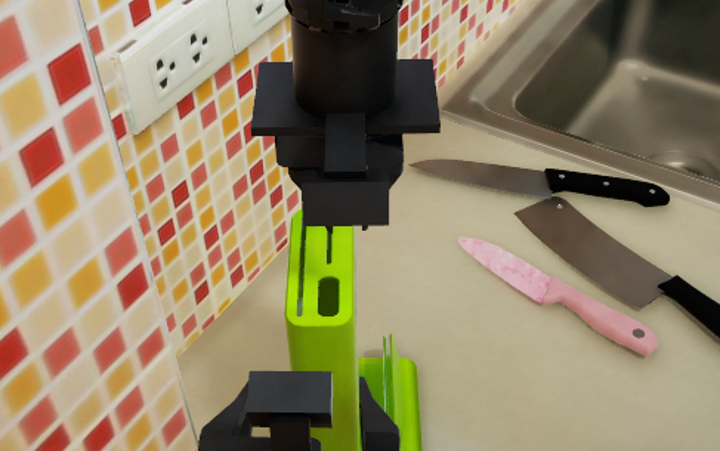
- point (x=308, y=262) vs the cleaver at (x=608, y=262) farther: The cleaver at (x=608, y=262)
- the pink knife at (x=637, y=333) depth estimate: 32.6 inches
- depth of the white wall socket at (x=139, y=68): 25.0 inches
- point (x=630, y=299) camera depth: 34.4 inches
- distance camera to point (x=532, y=48): 47.9 inches
